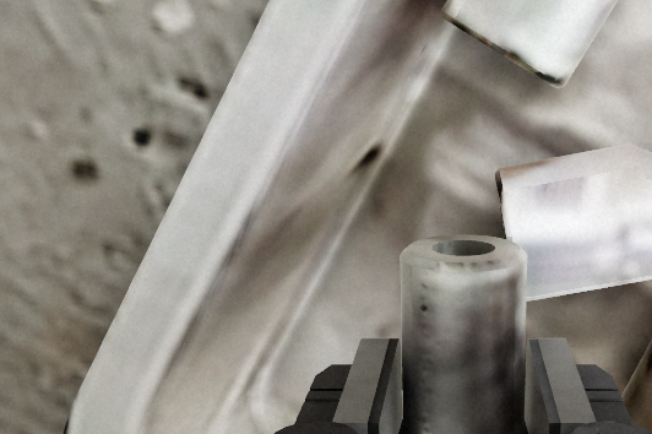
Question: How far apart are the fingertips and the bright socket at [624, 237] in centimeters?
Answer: Around 4.1 cm

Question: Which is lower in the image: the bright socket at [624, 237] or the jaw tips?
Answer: The jaw tips

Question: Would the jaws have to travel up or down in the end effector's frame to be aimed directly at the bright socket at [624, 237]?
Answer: Up

